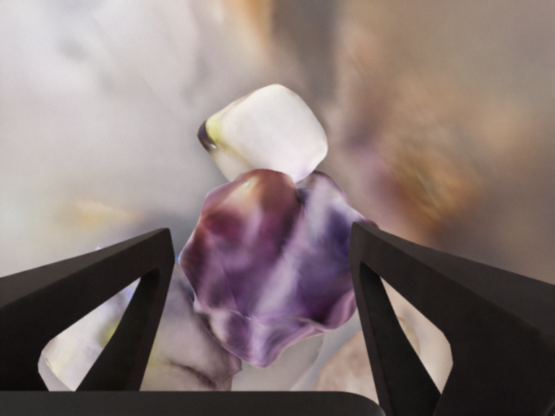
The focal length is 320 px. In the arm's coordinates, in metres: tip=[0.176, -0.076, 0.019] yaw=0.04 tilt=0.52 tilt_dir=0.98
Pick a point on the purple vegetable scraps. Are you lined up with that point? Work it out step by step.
Purple vegetable scraps: at (258, 248)
Spot straight below the gripper: (253, 236)
Error right in the picture ≈ 0.002 m
Error up in the picture ≈ -0.005 m
Picture right, in the arm's axes = (cos(yaw), sin(yaw)) = (cos(0.04), sin(0.04)) = (0.999, 0.040)
Picture up, in the arm's axes = (-sin(yaw), cos(yaw)) = (-0.040, 0.999)
Move = error right × picture right + error up × picture up = 0.002 × (0.999, 0.040) + (-0.005) × (-0.040, 0.999) = (0.002, -0.005) m
New position = tip + move = (0.176, -0.076) + (0.002, -0.005) = (0.178, -0.081) m
Distance to move = √(0.002² + (-0.005)²) = 0.005 m
Lined up (within 0.02 m)? 0.005 < 0.02, so yes
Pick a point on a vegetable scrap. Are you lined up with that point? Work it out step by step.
Vegetable scrap: at (295, 141)
Spot straight below the gripper: (253, 236)
Error right in the picture ≈ 0.016 m
Error up in the picture ≈ 0.035 m
Picture right, in the arm's axes = (cos(yaw), sin(yaw)) = (cos(0.04), sin(0.04)) = (0.999, 0.040)
Picture up, in the arm's axes = (-sin(yaw), cos(yaw)) = (-0.040, 0.999)
Move = error right × picture right + error up × picture up = 0.016 × (0.999, 0.040) + 0.035 × (-0.040, 0.999) = (0.015, 0.036) m
New position = tip + move = (0.176, -0.076) + (0.015, 0.036) = (0.191, -0.040) m
Distance to move = √(0.015² + 0.036²) = 0.039 m
Lined up (within 0.02 m)? 0.039 ≥ 0.02, so no
